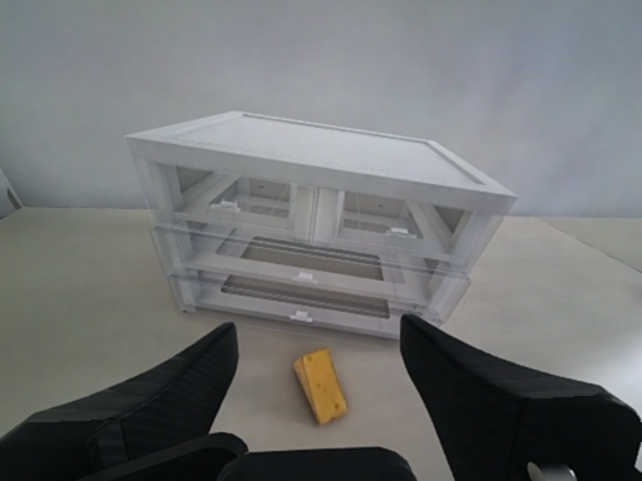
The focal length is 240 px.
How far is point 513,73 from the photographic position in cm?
55.6

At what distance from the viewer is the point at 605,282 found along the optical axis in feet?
1.786

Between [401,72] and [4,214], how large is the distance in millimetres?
844

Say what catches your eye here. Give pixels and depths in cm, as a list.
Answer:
- white drawer cabinet (304, 261): 27.0 cm
- yellow wedge (322, 392): 25.8 cm

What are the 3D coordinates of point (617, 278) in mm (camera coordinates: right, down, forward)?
(688, 89, 564)

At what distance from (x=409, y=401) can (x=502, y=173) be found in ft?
2.338

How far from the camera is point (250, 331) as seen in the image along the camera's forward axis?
0.332 meters

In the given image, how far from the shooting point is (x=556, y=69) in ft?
1.871

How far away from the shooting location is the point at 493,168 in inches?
27.23

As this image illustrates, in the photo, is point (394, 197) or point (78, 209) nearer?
point (394, 197)

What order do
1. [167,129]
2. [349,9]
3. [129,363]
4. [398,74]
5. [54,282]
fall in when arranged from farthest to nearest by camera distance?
[398,74]
[349,9]
[54,282]
[129,363]
[167,129]

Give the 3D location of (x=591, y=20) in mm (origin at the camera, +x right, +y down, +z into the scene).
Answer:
(585, -477, 527)

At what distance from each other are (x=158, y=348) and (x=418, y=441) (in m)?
0.311

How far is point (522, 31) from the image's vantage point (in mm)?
512

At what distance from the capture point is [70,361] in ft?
0.894

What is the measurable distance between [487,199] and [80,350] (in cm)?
46.1

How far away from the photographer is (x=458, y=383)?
70 millimetres

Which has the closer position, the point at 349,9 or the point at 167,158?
the point at 167,158
